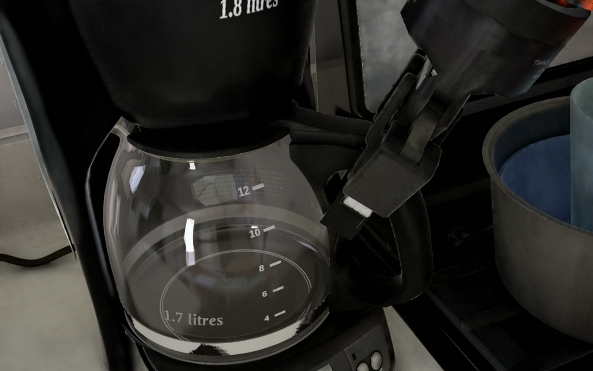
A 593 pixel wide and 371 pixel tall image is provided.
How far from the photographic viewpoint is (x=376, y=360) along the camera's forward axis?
467mm

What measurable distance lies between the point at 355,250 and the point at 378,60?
17.6cm

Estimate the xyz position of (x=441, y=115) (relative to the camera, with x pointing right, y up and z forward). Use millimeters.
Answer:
(68, 33, 337)

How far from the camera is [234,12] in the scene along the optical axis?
33.9 cm

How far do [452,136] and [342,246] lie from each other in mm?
239

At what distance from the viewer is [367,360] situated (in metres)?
0.47

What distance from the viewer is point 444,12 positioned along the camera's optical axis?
32.2 centimetres

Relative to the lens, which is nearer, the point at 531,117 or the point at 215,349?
the point at 215,349

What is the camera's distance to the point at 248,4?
1.116 ft

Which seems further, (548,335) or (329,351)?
(548,335)

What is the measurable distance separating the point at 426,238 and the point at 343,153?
0.245 ft

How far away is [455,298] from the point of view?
0.51 meters

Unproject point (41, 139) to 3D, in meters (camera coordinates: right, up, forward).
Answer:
(-0.150, 0.027, 0.422)

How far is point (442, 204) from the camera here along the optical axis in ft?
2.03

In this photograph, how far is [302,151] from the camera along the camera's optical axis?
1.317 feet

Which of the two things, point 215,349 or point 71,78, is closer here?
point 71,78

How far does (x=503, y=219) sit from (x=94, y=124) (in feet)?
0.86

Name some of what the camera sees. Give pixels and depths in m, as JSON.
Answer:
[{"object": "stove grate", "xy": [458, 302], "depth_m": 0.505}]
